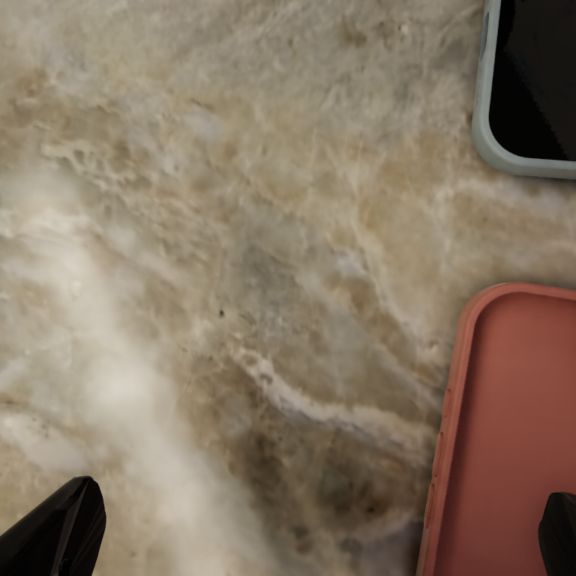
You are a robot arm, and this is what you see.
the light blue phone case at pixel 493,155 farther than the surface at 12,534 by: 0.053 meters
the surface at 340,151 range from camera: 0.145 meters
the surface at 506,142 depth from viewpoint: 0.130 meters
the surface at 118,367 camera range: 0.150 meters
